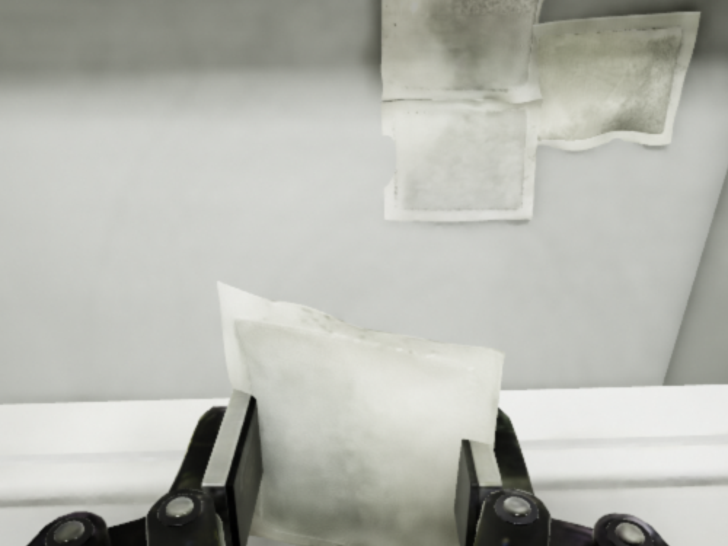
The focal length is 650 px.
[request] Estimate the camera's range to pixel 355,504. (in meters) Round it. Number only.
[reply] 0.15
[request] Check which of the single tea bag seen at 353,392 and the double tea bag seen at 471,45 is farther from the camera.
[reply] double tea bag
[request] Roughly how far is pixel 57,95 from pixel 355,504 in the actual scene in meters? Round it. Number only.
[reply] 0.25
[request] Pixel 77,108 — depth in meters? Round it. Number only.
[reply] 0.31
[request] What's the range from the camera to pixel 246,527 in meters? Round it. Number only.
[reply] 0.14
